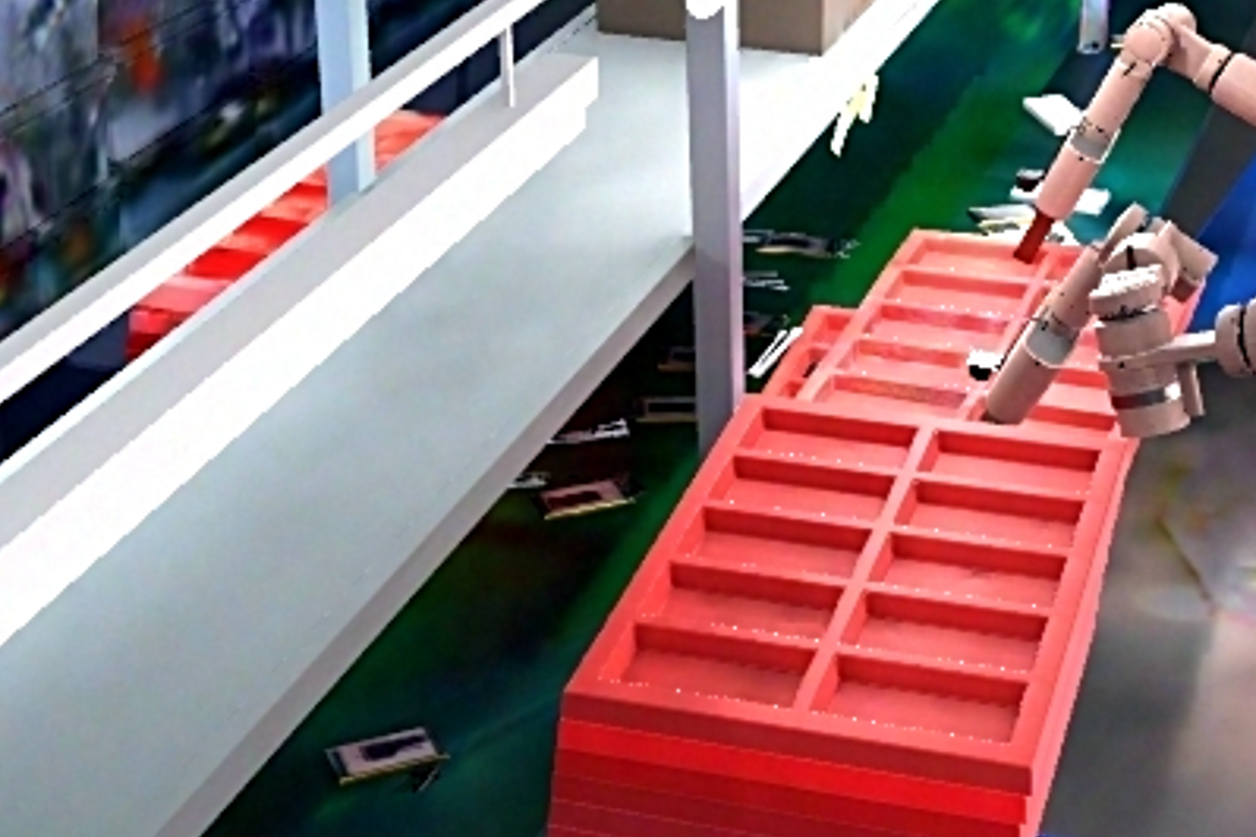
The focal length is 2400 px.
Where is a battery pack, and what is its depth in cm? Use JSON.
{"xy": [413, 750], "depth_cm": 239.2}
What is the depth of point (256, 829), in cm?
230.0
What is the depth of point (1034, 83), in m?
4.13
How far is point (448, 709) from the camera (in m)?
2.47
